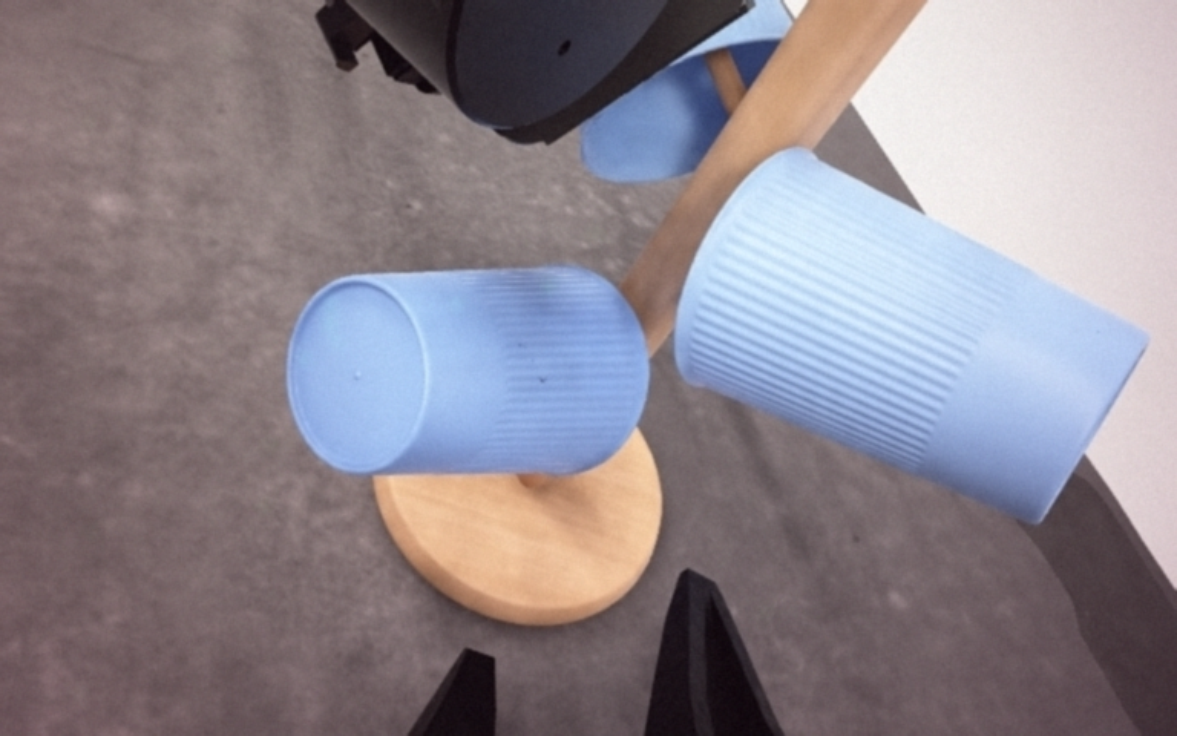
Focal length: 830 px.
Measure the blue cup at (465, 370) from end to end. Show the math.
Real size ≈ 12.9 cm
Edges: (286, 370), (649, 370)
Size in pixels = 649 - 286 = 363 px
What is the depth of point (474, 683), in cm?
25.0
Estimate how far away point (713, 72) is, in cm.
27.8
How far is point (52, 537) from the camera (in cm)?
32.9
